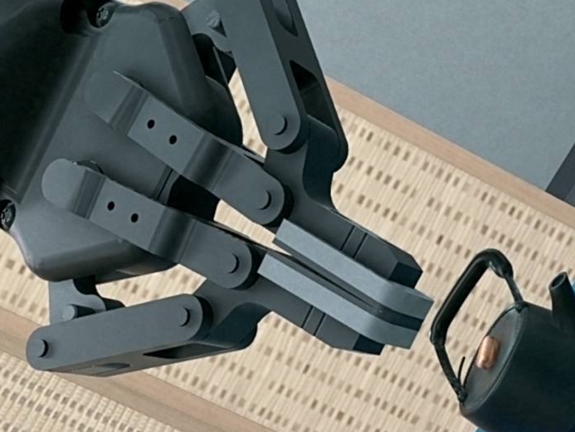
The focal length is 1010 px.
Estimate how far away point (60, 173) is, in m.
0.267
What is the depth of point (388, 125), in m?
1.377
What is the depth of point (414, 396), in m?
1.444
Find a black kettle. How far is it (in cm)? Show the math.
Pixel: (526, 406)
Edge pixels: (470, 422), (570, 282)
Size in the image = √((570 - 470)² + (422 - 282)²) = 172 px
Actual size ≈ 10.0 cm
Distance = focal length · actual size / size in the image = 1010 · 10.0 / 172 = 58.7 cm
